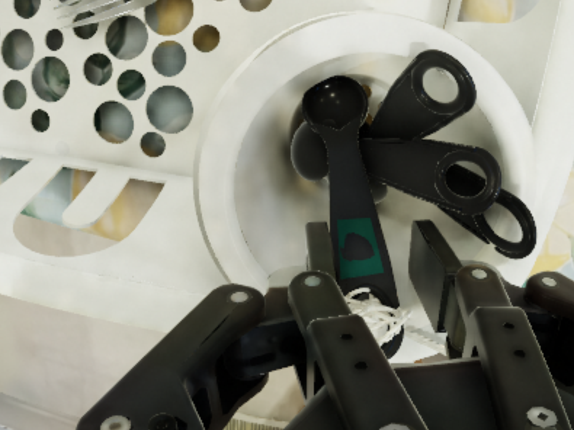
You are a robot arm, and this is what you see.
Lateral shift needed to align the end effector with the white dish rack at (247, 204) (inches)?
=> left 1.6
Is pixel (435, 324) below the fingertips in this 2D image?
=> yes
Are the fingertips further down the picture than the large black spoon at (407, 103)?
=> yes
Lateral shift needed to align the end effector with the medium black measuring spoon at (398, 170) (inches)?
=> right 0.6
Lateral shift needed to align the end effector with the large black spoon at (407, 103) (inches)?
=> right 0.6
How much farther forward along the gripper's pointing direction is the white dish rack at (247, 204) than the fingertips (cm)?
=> 2.2
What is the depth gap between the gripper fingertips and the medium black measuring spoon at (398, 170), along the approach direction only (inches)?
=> 1.1
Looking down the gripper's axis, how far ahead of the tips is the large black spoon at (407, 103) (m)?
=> 0.020
